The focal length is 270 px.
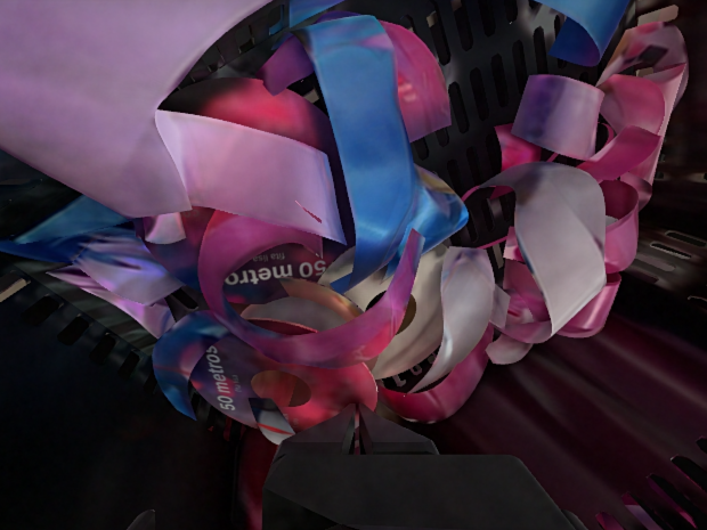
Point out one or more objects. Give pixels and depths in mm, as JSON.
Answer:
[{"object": "loose pink ribbon curls", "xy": [542, 116], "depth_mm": 138}, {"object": "loose lilac ribbon", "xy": [83, 112], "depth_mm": 58}, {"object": "loose white ribbon", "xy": [561, 274], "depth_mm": 131}, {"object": "loose blue ribbon", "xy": [367, 151], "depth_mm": 105}]

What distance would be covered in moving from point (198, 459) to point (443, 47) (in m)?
0.278

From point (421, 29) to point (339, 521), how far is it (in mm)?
207

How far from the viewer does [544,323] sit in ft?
0.576

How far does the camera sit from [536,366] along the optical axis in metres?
0.184

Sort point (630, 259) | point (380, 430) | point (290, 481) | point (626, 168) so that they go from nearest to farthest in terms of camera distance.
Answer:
point (290, 481) → point (380, 430) → point (626, 168) → point (630, 259)

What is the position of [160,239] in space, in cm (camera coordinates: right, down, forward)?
(-8.4, -1.1, 12.0)

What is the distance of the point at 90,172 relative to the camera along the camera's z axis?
7.0 cm

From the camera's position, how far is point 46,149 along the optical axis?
0.209ft

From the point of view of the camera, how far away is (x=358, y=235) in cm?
11.5

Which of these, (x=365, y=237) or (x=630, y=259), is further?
(x=630, y=259)

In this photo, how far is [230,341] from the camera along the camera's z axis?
0.131 meters

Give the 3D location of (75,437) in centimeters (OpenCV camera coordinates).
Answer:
(-11.8, 7.3, 11.7)

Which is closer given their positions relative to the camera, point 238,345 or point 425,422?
point 238,345

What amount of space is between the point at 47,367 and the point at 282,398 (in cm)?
10.7

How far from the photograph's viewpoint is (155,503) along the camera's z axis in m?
0.128

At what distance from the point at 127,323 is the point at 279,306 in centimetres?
9.4

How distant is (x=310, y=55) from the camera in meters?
0.092
